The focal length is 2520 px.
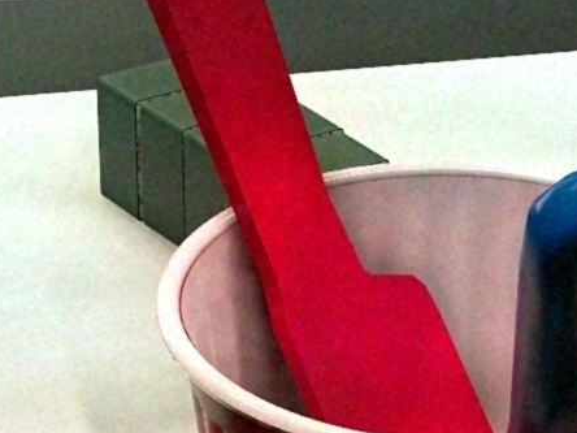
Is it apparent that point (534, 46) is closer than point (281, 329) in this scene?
No

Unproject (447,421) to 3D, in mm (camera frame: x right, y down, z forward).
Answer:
(30, 38, 472)

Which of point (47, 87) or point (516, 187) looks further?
point (47, 87)

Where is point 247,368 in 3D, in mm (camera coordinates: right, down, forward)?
(-8, 28, 461)

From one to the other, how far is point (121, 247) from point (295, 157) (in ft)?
0.749

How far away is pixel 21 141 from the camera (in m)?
0.738

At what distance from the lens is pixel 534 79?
77.9 cm

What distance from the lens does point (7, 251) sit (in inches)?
26.47

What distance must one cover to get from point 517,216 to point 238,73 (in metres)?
0.062

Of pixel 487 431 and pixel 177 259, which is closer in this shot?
pixel 177 259

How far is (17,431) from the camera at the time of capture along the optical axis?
58.8 cm

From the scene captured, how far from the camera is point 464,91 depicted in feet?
2.528

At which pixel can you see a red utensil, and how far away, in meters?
(225, 53), 0.443 meters

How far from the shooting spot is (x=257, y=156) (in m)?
0.446

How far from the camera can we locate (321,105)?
761 mm

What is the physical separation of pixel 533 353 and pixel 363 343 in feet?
0.324

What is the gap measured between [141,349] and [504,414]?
0.162 meters

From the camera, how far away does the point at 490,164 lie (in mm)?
468
